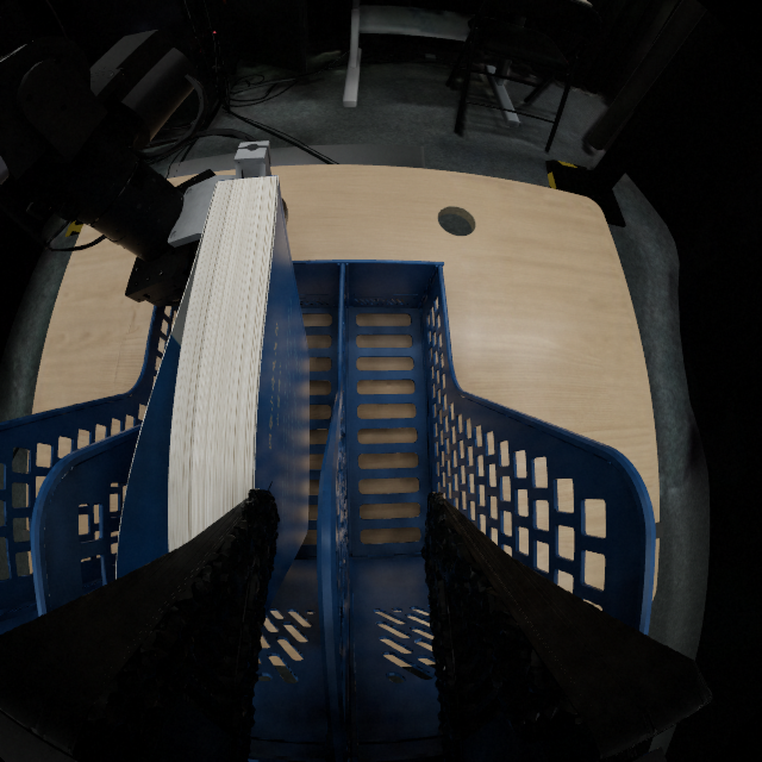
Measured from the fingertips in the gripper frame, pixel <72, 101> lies 13.7 cm to the left, 15.4 cm up and 7.5 cm forward.
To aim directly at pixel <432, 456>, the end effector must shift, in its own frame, down.
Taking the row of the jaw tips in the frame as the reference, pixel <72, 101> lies above it.
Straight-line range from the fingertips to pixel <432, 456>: 24.7 cm.
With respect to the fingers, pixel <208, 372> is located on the left.
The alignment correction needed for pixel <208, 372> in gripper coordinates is 4.7 cm to the left and 2.8 cm up.
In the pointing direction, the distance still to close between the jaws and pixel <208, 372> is 3.3 cm.
